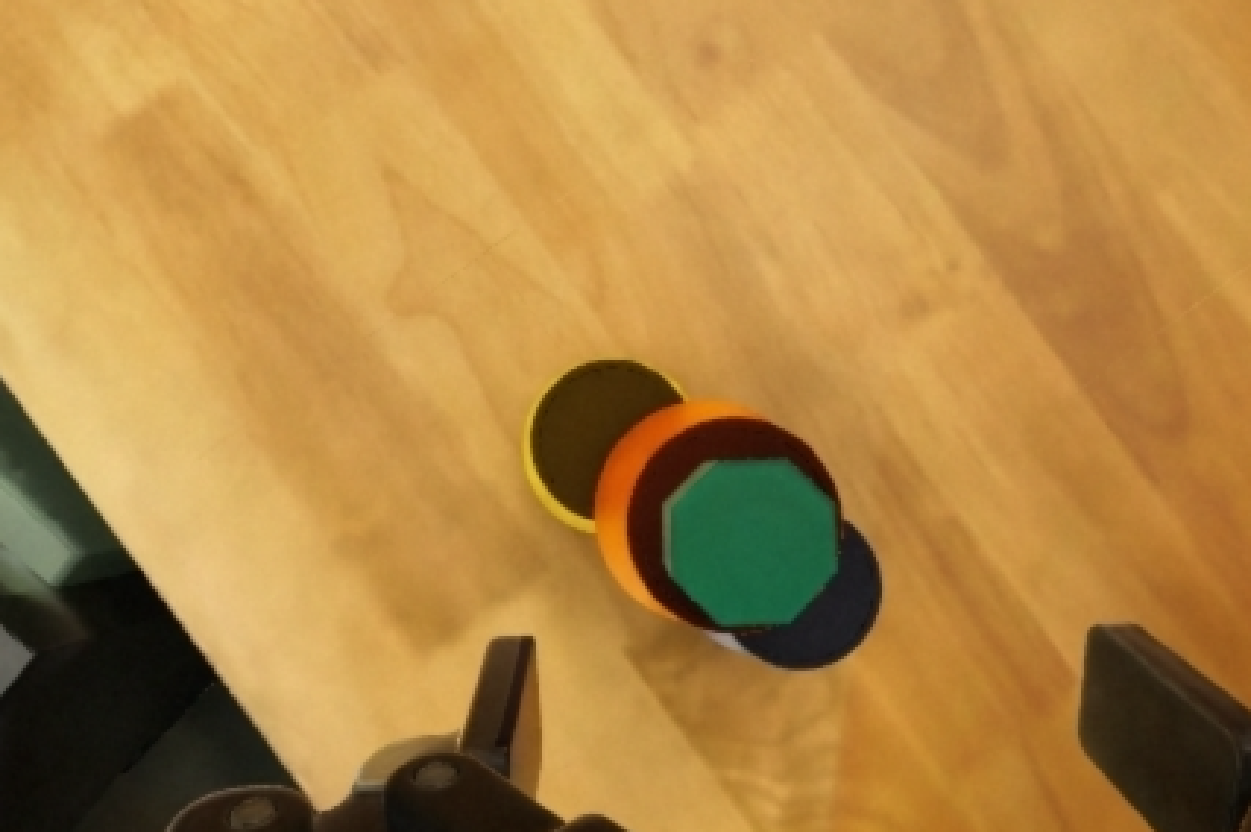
The true width of the green octagonal block is 0.040 m.
From the camera's viewpoint, the farther of the yellow cup located at (596, 402) and the green octagonal block is the yellow cup.
